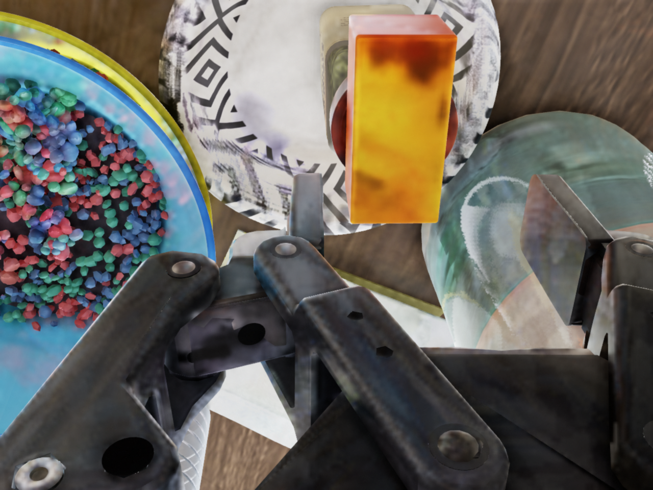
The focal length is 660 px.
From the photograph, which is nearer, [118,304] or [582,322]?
[118,304]

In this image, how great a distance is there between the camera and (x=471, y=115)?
0.981 ft

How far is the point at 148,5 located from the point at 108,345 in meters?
0.250

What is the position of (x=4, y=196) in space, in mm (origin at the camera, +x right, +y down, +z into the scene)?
(-145, -22, 297)

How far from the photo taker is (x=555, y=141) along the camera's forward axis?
11.91 inches

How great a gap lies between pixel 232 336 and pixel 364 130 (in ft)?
0.306

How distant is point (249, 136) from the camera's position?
1.081ft

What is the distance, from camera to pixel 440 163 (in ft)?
0.660

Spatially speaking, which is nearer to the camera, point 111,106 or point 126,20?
point 111,106

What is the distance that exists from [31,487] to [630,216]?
222 millimetres

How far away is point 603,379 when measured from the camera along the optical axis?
0.319 ft

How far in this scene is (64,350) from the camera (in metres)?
0.326

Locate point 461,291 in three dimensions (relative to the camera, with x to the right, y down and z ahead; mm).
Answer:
(58, 20, 285)

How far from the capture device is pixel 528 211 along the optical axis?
16.8 cm

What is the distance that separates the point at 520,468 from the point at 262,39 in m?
0.269

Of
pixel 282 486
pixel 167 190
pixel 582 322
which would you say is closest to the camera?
pixel 282 486

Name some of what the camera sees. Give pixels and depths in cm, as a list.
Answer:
- orange block (388, 46): 18.3 cm
- colorful pebbles (38, 231): 30.4 cm

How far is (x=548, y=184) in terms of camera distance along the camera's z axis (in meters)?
0.158
